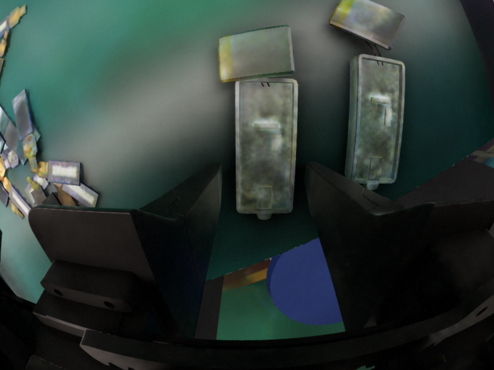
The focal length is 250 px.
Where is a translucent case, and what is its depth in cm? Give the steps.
Location: (266, 100)
Edge pixels: (235, 126), (297, 119)
Span in pixels = √((297 − 235)² + (126 − 119)²) = 62 px
Actual span ≈ 2.6 cm
Distance = focal length × actual span / span in pixels = 250 × 2.6 / 62 = 10.5 cm
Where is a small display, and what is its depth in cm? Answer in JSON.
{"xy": [58, 170], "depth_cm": 11.1}
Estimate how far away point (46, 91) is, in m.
0.101
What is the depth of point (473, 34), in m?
0.089
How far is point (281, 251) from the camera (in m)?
0.129
